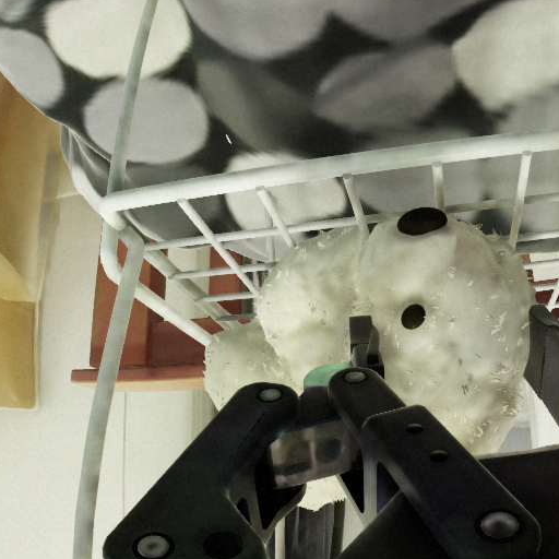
Question: How far does pixel <45, 56> lie from the point of view of this shot? Measure in cm. Round it.
Answer: 32 centimetres.

Question: Distance to pixel <68, 432> exceeds distance to pixel <71, 156> by how much? Measure in cm. Round it.
Answer: 89 centimetres.

Question: What depth would a depth sensor at the camera report for pixel <318, 61>? Measure in cm. Round it.
Answer: 30 centimetres.

Question: Let me check the distance from pixel <45, 56> to pixel <318, 61>. Measure in cm. Round it.
Answer: 17 centimetres.

Question: Which one is deeper in the image, pixel <64, 308> or pixel <372, 218>?
Answer: Pixel <64, 308>.

